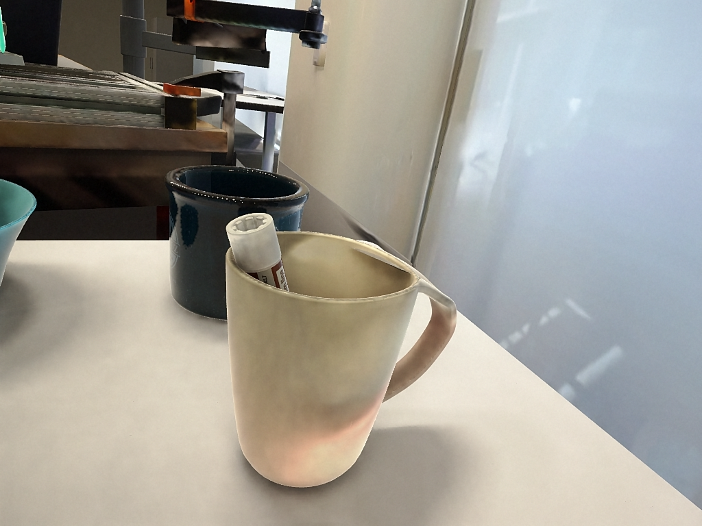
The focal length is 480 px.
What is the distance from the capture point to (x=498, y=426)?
11.07 inches

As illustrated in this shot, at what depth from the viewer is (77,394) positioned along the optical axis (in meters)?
0.253

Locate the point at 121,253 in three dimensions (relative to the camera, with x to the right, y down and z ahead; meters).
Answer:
(-0.204, -0.008, 0.424)

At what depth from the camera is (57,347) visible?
28.7 centimetres

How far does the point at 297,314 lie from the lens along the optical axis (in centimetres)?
17.0

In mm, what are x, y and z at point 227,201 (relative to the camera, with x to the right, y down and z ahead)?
(-79, -39, 304)

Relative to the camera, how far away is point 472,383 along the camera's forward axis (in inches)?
12.56

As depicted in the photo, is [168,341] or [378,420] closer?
[378,420]

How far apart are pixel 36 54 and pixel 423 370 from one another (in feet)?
2.381

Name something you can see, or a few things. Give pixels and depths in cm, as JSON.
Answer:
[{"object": "beige cup", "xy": [285, 354], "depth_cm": 17.8}]

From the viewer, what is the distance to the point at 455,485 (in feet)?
0.768

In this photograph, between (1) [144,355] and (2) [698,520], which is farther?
(1) [144,355]

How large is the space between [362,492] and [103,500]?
0.111 m

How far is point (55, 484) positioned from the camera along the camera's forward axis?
0.659ft

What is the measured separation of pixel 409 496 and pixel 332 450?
50 millimetres

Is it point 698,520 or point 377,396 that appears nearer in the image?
point 377,396

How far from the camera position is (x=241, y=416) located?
207mm

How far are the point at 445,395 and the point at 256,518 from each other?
0.144m
